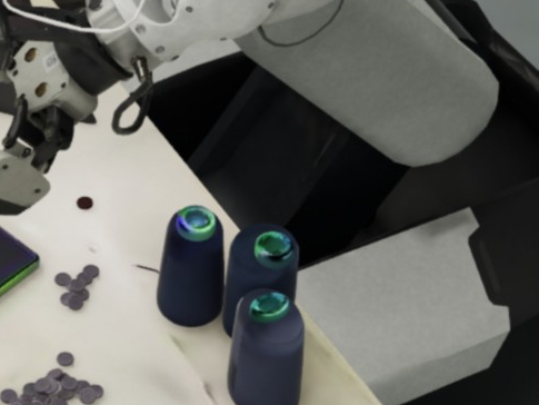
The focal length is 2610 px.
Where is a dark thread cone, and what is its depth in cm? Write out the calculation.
Location: (191, 292)
Edges: (160, 265), (224, 265)
Apparent size = 224 − 160 = 64 px
Actual size ≈ 5.4 cm
Distance = focal length × actual size / apparent size = 2610 × 5.4 / 64 = 220.2 cm
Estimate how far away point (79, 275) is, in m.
2.25
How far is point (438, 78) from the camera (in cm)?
260.9
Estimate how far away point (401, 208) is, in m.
2.95
